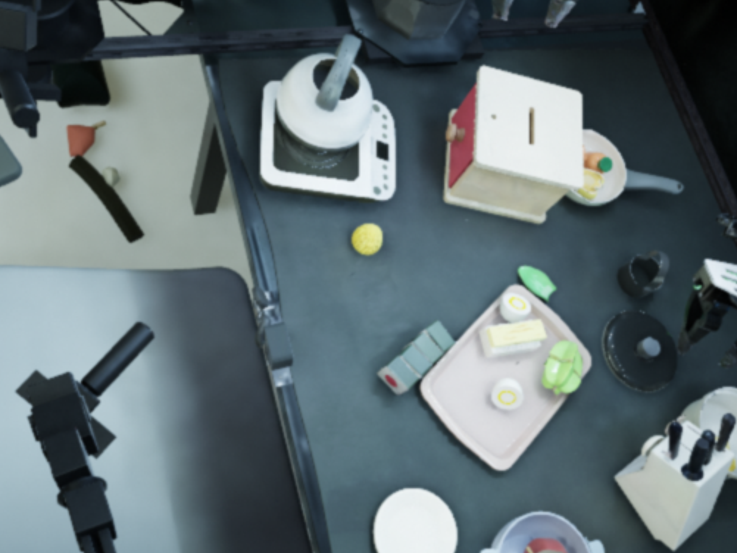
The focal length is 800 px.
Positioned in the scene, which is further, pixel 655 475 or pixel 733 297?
pixel 655 475

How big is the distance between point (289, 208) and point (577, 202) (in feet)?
1.369

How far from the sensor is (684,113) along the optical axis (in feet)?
4.178

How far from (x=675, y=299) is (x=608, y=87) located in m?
0.353

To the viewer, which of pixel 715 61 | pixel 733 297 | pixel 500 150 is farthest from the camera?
pixel 715 61

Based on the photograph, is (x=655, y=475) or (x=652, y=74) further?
(x=652, y=74)

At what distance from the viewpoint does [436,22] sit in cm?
111.1

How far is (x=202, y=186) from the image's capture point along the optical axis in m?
1.665

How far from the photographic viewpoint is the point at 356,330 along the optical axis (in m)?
0.978

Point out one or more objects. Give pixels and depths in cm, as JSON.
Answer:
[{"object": "slanted block", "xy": [662, 499], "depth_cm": 94.2}, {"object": "white toy kettle", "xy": [306, 105], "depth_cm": 96.9}, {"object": "toy cooker", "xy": [330, 175], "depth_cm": 100.7}, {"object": "white plate", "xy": [425, 546], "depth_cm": 90.2}, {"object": "pot lid", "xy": [650, 347], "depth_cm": 105.8}, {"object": "wooden drawer box", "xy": [503, 150], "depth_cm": 100.5}]

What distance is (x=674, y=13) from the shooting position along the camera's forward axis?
128.9 centimetres

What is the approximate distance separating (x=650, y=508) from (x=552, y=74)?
2.133ft

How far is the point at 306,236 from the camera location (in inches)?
39.57

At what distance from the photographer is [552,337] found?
41.51 inches

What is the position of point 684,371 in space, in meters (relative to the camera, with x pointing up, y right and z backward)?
(-0.131, 0.436, -1.100)

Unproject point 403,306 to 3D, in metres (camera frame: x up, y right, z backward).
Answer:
(-0.038, 0.045, -1.009)

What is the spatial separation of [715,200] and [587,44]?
316 mm

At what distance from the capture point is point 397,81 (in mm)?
1137
